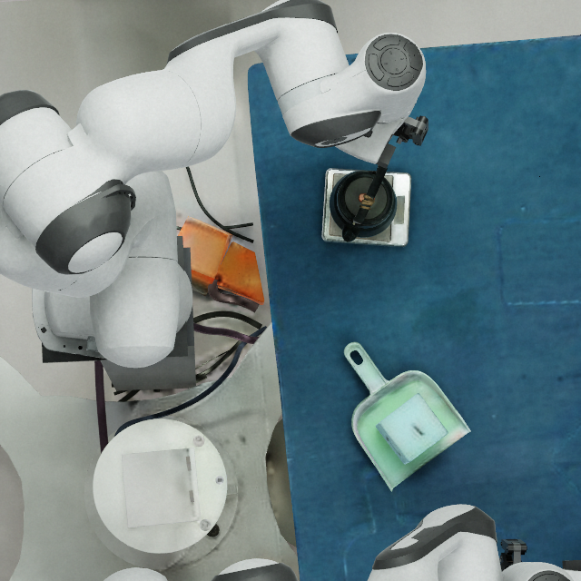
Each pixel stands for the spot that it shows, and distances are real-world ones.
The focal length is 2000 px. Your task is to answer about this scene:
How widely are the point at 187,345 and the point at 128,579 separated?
489 mm

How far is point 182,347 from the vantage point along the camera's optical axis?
2.793 m

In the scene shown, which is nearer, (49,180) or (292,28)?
(49,180)

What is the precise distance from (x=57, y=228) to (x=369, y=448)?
0.831 meters

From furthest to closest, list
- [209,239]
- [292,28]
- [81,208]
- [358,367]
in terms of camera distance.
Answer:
[209,239] > [358,367] > [292,28] > [81,208]

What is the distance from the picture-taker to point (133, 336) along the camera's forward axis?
2415mm

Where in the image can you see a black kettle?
(341, 217)

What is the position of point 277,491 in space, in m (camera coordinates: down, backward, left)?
(0.352, -3.495, 0.023)

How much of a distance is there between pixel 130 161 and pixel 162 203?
0.316 meters

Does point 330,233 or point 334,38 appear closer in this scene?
point 334,38

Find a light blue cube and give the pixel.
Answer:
[407, 430]

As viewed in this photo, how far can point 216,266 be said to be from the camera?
349.1 centimetres

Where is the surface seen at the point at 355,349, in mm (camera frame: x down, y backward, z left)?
(82, -2790, -91)

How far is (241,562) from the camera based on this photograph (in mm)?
2127

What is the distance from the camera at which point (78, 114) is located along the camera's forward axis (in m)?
2.150

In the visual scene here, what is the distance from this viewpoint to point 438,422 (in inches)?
107.47

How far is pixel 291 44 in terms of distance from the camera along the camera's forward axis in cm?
235.8

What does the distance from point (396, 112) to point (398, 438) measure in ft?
1.728

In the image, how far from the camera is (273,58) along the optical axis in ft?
7.784
